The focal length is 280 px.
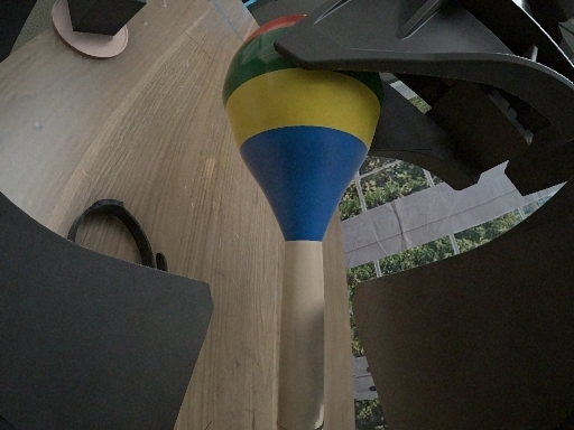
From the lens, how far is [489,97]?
103 mm

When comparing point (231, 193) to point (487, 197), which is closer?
point (231, 193)

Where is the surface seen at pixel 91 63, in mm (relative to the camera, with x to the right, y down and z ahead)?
(-175, -136, 186)

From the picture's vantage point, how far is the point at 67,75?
0.163 m

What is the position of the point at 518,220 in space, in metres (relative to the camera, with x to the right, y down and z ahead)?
(0.543, 0.012, 0.511)

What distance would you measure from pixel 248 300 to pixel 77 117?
25.4cm

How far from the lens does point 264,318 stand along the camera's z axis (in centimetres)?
32.8

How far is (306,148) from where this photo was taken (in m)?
0.076

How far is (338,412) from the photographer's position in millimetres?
429

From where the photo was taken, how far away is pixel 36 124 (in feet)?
0.447

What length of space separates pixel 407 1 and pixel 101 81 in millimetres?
246

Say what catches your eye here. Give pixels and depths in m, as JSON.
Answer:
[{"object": "striped maraca", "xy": [324, 119], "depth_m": 0.073}, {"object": "pink round coaster", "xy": [102, 47], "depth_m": 0.195}]

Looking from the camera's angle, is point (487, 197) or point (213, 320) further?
point (487, 197)

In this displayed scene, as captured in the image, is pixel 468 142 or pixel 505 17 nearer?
pixel 505 17

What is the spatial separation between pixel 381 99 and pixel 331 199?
0.040 meters

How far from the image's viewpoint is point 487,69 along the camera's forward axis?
0.065 m

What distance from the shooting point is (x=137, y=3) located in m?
0.179

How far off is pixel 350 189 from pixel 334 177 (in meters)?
0.777
